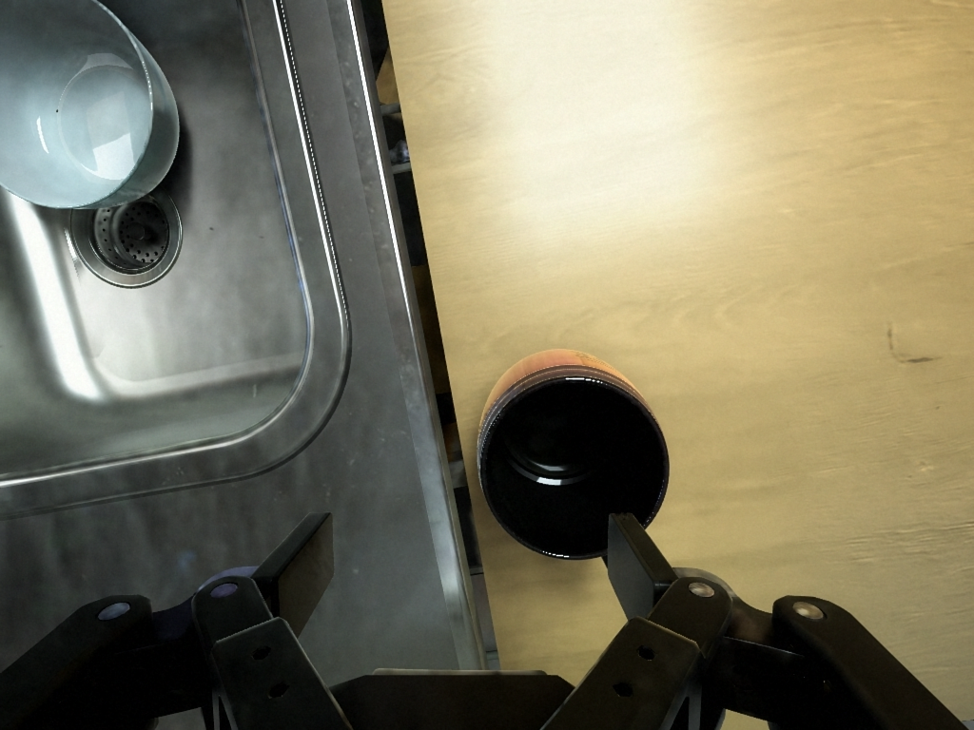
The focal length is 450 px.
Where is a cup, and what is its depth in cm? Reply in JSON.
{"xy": [570, 405], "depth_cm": 29.8}
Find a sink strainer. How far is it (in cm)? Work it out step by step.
Location: (146, 225)
Endpoints: (96, 245), (168, 225)
Apparent size = sqrt((168 - 96)^2 + (245 - 225)^2) = 75 px
True size ≈ 8.1 cm
Distance = focal length * true size / apparent size = 450 * 8.1 / 75 = 48.6 cm
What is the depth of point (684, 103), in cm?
27.9
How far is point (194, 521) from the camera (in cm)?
33.1
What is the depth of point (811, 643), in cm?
8.0
